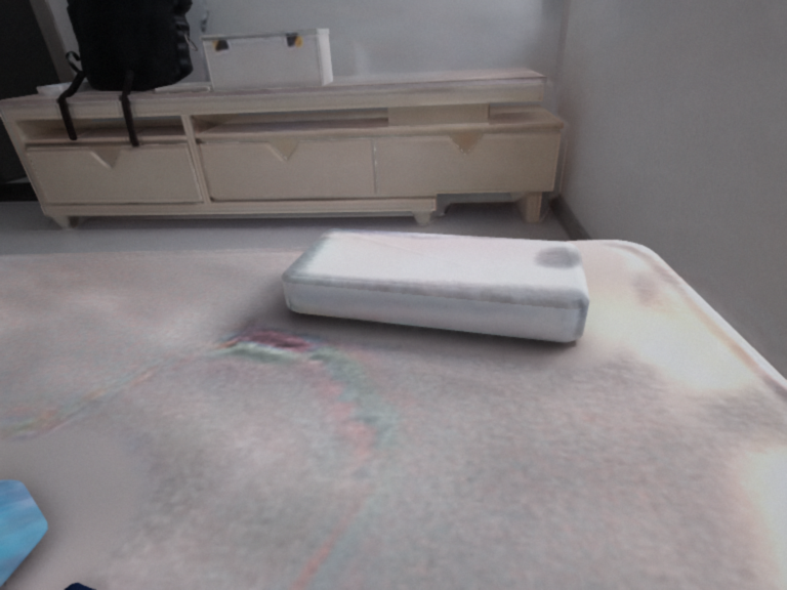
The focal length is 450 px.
real length of the white case in m? Roughly is fine.
0.4

Could you estimate how far the backpack is from the camera in m? Roughly is fine.
1.4

Measure how far the backpack at (125, 53) and the white case at (299, 57) are from each other. (Unit: m) Roughly is fine.
0.6

Give the depth of the white case relative to the camera. (Unit: m) Roughly is fine.
1.3

